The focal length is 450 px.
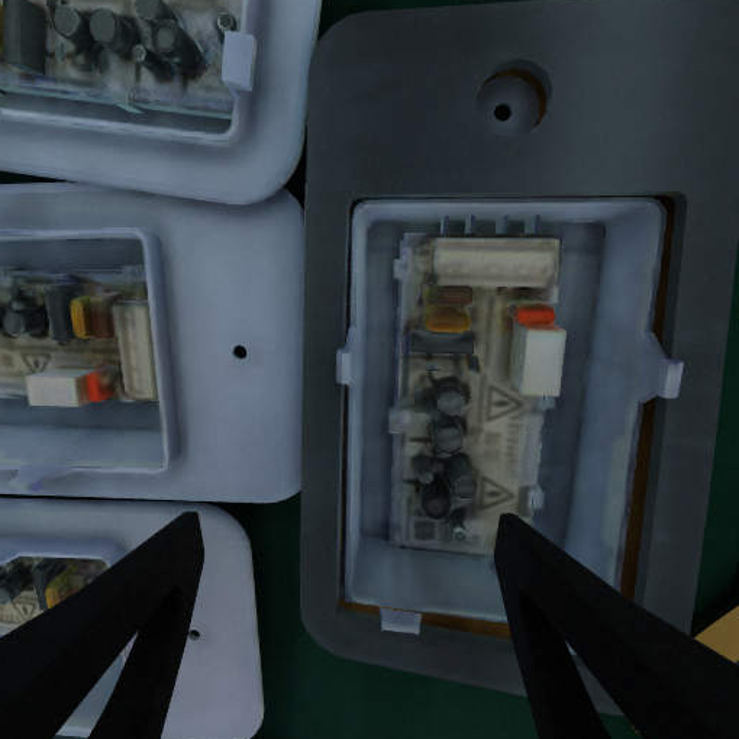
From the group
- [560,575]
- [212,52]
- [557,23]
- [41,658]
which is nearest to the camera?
[41,658]

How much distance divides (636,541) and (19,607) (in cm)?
23.1

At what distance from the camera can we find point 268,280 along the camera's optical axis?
0.13 m

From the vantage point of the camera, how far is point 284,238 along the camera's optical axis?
0.414ft

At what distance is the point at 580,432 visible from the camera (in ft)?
0.51

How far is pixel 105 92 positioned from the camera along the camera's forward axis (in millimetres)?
128

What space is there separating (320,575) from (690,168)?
0.14 m

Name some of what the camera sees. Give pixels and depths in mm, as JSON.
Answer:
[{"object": "grey gasket", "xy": [674, 131], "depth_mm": 101}]

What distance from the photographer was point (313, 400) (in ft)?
0.40

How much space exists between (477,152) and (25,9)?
0.14m

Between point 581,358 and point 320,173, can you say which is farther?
point 581,358

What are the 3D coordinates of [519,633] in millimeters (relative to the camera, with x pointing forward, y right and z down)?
(96, 29, 52)

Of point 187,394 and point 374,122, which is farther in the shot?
point 187,394

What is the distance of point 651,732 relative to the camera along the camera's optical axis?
5.9 cm

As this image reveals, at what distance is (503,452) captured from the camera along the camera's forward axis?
151 millimetres

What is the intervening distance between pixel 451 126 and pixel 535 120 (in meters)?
0.03

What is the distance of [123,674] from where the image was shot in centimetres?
8.3

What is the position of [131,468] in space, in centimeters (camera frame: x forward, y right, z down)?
(13.8, -7.6, 3.0)
